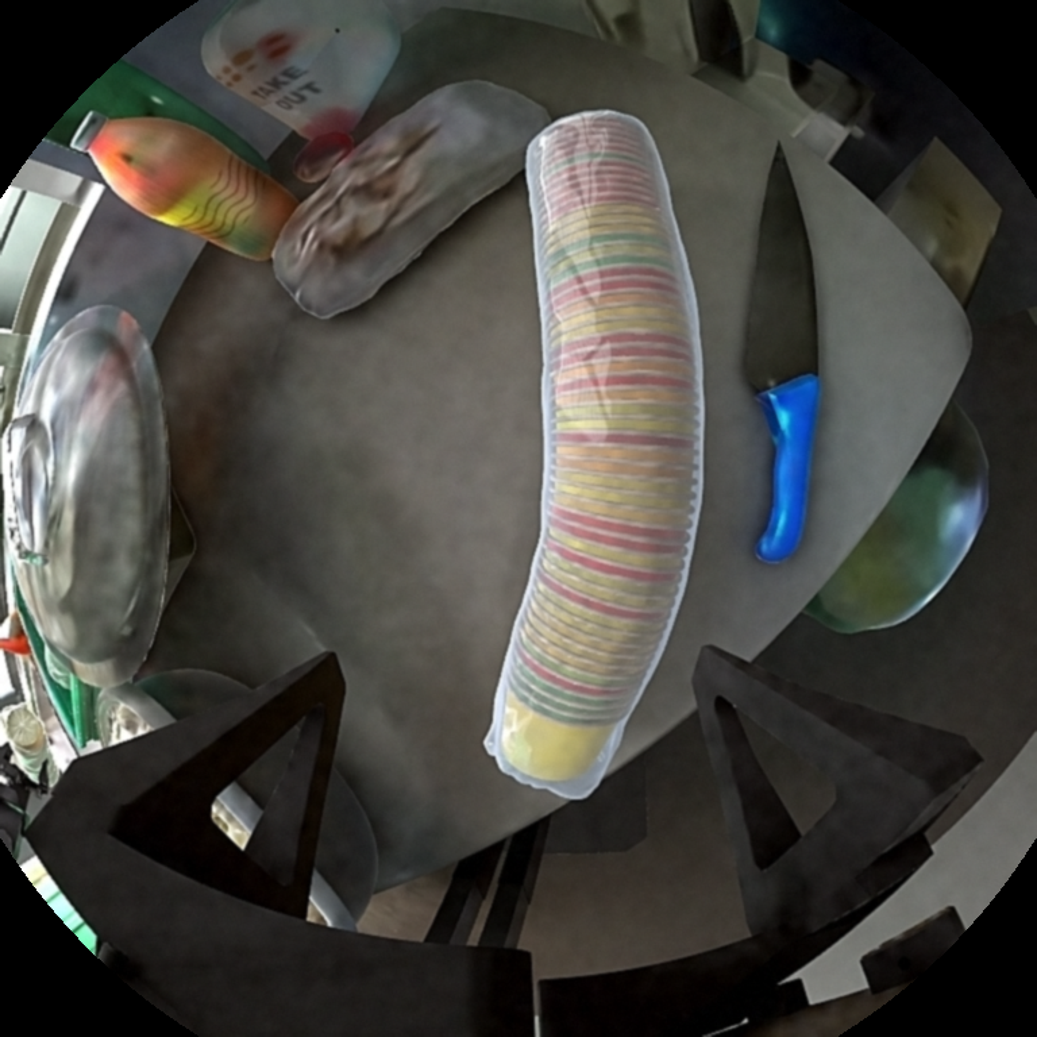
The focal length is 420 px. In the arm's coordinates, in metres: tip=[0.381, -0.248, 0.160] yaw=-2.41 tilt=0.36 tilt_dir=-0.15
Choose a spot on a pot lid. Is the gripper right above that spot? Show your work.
Pot lid: pixel (104, 388)
Going straight down, the gripper lands at: (565, 570)
Offset right in the image ≈ -0.330 m
Offset up in the image ≈ 0.131 m
Image right, in the arm's axes = (cos(yaw), sin(yaw)) = (cos(-2.41), sin(-2.41)) = (-0.744, -0.668)
Image up, in the arm's axes = (-sin(yaw), cos(yaw)) = (0.668, -0.744)
Move = offset right × image right + offset up × image up = -0.330 × (-0.744, -0.668) + 0.131 × (0.668, -0.744) = (0.333, 0.123) m
Goal = tip + move = (0.381, -0.248) + (0.333, 0.123) = (0.714, -0.125) m
Distance to move = √(0.333² + 0.123²) = 0.355 m
Lined up (within 0.02 m)? 0.355 ≥ 0.02, so no
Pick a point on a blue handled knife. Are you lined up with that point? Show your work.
Blue handled knife: pixel (787, 362)
Going straight down, the gripper lands at: (565, 570)
Offset right in the image ≈ 0.155 m
Offset up in the image ≈ 0.132 m
Image right, in the arm's axes = (cos(yaw), sin(yaw)) = (cos(-2.41), sin(-2.41)) = (-0.744, -0.668)
Image up, in the arm's axes = (-sin(yaw), cos(yaw)) = (0.668, -0.744)
Move = offset right × image right + offset up × image up = 0.155 × (-0.744, -0.668) + 0.132 × (0.668, -0.744) = (-0.027, -0.202) m
Goal = tip + move = (0.381, -0.248) + (-0.027, -0.202) = (0.354, -0.450) m
Distance to move = √((-0.027)² + (-0.202)²) = 0.204 m
Lined up (within 0.02 m)? 0.204 ≥ 0.02, so no
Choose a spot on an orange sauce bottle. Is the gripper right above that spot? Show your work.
Orange sauce bottle: pixel (211, 187)
Going straight down, the gripper lands at: (565, 570)
Offset right in the image ≈ -0.268 m
Offset up in the image ≈ 0.299 m
Image right, in the arm's axes = (cos(yaw), sin(yaw)) = (cos(-2.41), sin(-2.41)) = (-0.744, -0.668)
Image up, in the arm's axes = (-sin(yaw), cos(yaw)) = (0.668, -0.744)
Move = offset right × image right + offset up × image up = -0.268 × (-0.744, -0.668) + 0.299 × (0.668, -0.744) = (0.399, -0.043) m
Goal = tip + move = (0.381, -0.248) + (0.399, -0.043) = (0.780, -0.291) m
Distance to move = √(0.399² + (-0.043)²) = 0.401 m
Lined up (within 0.02 m)? 0.401 ≥ 0.02, so no
